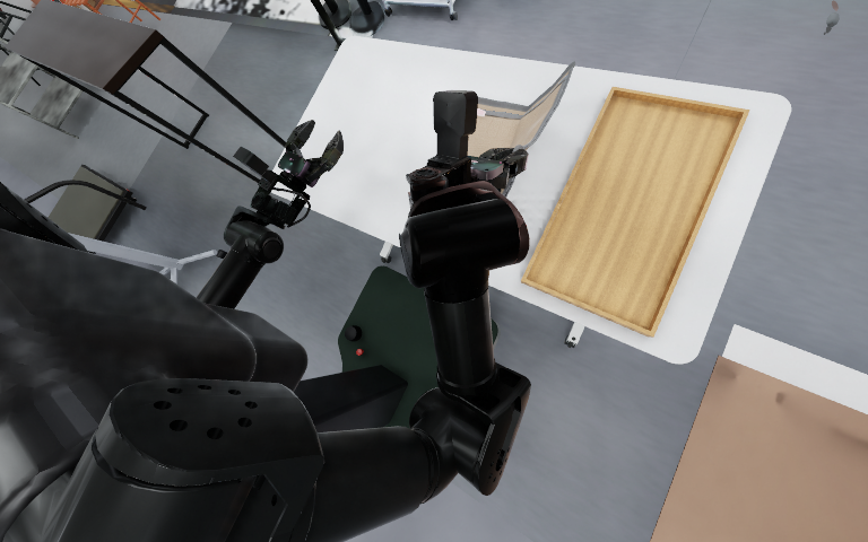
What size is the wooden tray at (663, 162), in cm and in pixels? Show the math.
Physical size ≈ 48.0 cm
Edge pixels: (586, 304), (671, 106)
Size in the image = √((671 - 586)² + (304 - 106)²) = 215 px
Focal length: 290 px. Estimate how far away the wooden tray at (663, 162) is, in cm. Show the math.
Depth = focal length · physical size / size in the image = 290 · 48.0 / 215 = 64.7 cm
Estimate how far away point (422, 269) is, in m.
0.28
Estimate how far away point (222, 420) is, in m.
0.17
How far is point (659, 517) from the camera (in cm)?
107.7
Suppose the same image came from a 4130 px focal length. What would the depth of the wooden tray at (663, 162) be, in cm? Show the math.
Depth = focal length · physical size / size in the image = 4130 · 48.0 / 215 = 922.0 cm
